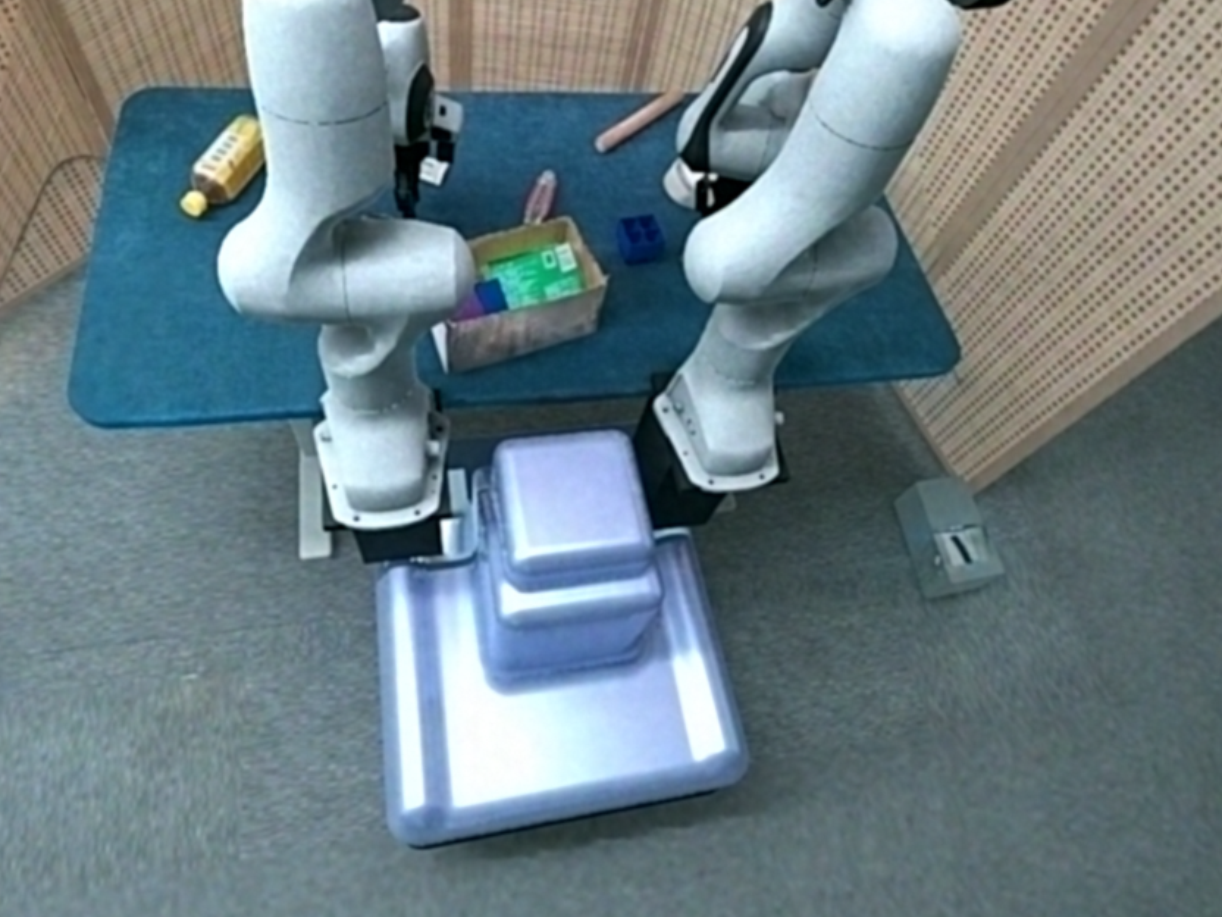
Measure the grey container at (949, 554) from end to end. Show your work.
Actual size: about 28.2 cm
Opposite edges: (930, 480), (967, 590)
Size in pixels = sqrt((967 - 930)^2 + (590 - 480)^2) = 116 px
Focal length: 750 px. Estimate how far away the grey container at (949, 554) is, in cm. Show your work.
Depth = focal length * actual size / size in pixels = 750 * 28.2 / 116 = 182.3 cm
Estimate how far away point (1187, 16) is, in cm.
124.4
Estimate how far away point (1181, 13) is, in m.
1.25
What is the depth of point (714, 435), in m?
1.05
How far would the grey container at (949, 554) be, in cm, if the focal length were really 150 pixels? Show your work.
Depth = focal length * actual size / size in pixels = 150 * 28.2 / 116 = 36.5 cm
